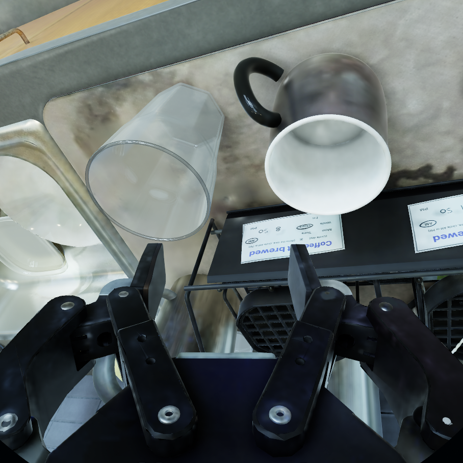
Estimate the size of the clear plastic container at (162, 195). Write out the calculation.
Physical size ≈ 13.0 cm
Opposite edges: (113, 223), (224, 117)
Size in the image = √((224 - 113)² + (223 - 117)²) = 153 px
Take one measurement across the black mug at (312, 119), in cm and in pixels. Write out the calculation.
Physical size ≈ 11.8 cm
Opposite edges: (307, 58), (320, 215)
Size in the image = √((320 - 307)² + (215 - 58)²) = 158 px
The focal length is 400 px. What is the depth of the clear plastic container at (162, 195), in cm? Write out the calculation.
Depth = focal length · physical size / size in the image = 400 · 13.0 / 153 = 34.0 cm
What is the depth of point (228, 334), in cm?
48.1
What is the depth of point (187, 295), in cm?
37.6
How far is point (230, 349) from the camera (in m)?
0.48
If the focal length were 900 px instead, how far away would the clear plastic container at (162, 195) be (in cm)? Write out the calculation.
Depth = focal length · physical size / size in the image = 900 · 13.0 / 153 = 76.5 cm
